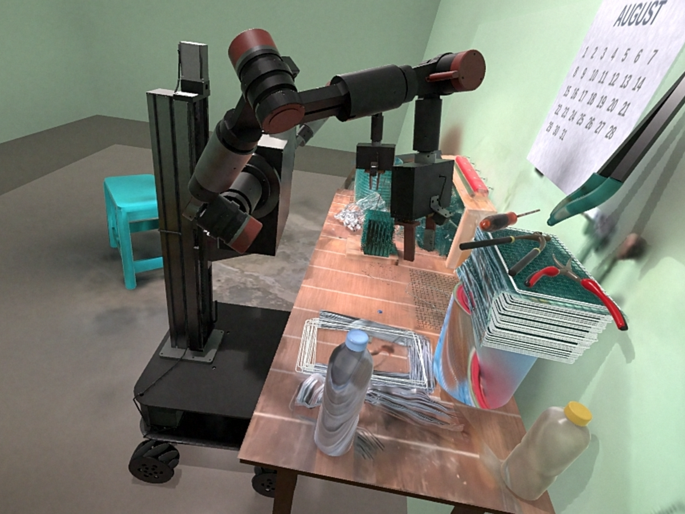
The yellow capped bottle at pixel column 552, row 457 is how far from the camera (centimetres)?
About 60.3 centimetres.
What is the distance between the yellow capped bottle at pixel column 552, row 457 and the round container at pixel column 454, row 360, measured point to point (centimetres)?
About 23.8 centimetres.
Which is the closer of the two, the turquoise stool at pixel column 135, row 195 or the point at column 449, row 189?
The point at column 449, row 189.
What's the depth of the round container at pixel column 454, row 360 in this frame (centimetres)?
About 80.0 centimetres.
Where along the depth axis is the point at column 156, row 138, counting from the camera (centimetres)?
About 98.7 centimetres.
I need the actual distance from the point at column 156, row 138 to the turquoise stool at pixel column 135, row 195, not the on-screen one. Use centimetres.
About 127.8 centimetres.
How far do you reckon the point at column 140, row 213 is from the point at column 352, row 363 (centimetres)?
About 187.6 centimetres.
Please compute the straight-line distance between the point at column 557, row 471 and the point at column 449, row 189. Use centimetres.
About 49.1 centimetres.
